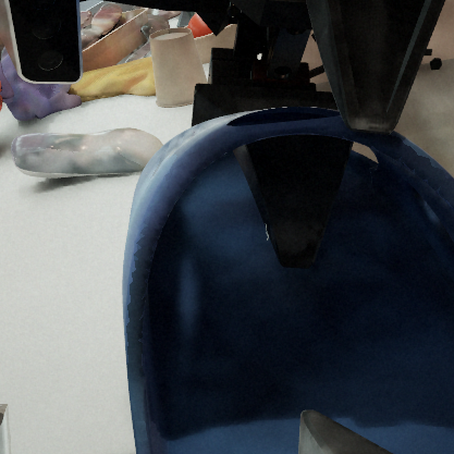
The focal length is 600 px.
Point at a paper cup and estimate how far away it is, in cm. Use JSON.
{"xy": [180, 78], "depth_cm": 75.3}
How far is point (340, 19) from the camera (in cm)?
12.4
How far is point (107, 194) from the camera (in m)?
0.570
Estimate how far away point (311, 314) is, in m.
0.179
